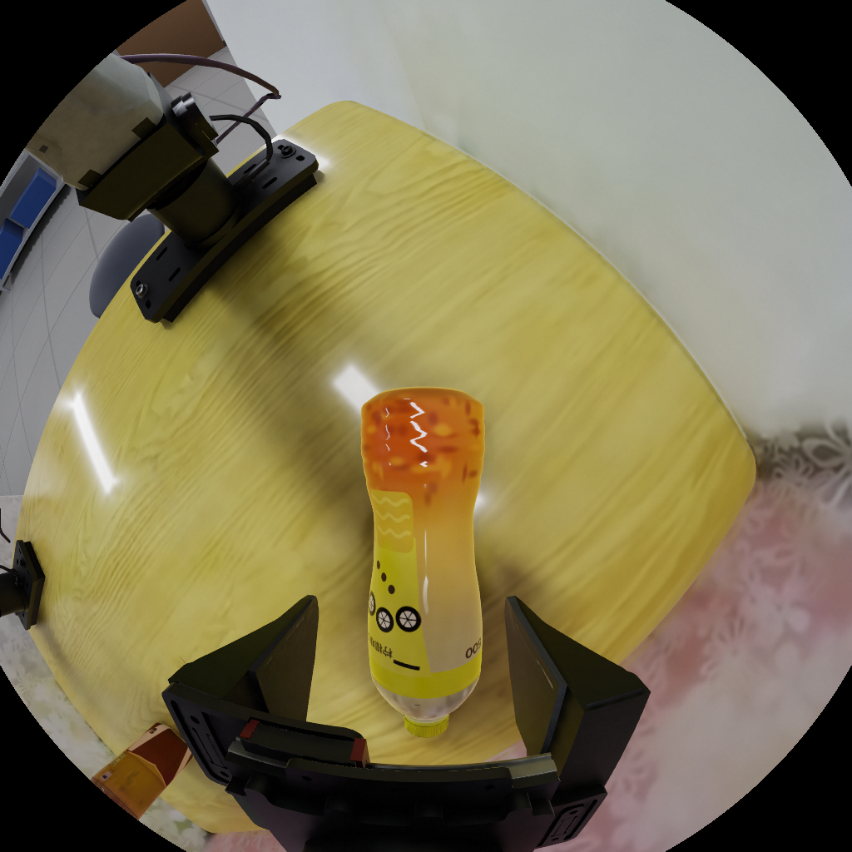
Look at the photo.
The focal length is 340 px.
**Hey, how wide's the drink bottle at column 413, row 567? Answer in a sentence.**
Measured across, the drink bottle at column 413, row 567 comes to 5.2 centimeters.

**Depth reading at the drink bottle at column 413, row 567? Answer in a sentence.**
The drink bottle at column 413, row 567 has a depth from the camera of 15.1 centimeters.

